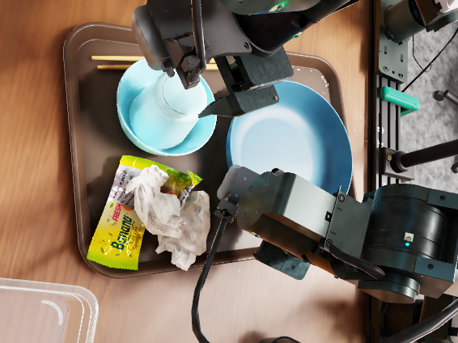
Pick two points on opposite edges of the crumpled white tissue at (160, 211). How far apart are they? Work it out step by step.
Real size ≈ 8.1 cm
Edges: (141, 172), (174, 237)
Size in the image = √((174 − 141)² + (237 − 172)²) = 73 px
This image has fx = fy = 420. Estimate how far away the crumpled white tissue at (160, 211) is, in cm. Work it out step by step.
Distance = focal length × real size / size in the image = 420 × 8.1 / 73 = 46.6 cm
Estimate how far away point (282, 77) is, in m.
0.373
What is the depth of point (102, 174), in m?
0.484
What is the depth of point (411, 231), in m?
0.301
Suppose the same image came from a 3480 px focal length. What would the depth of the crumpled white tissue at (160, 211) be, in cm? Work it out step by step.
Distance = focal length × real size / size in the image = 3480 × 8.1 / 73 = 386.1 cm
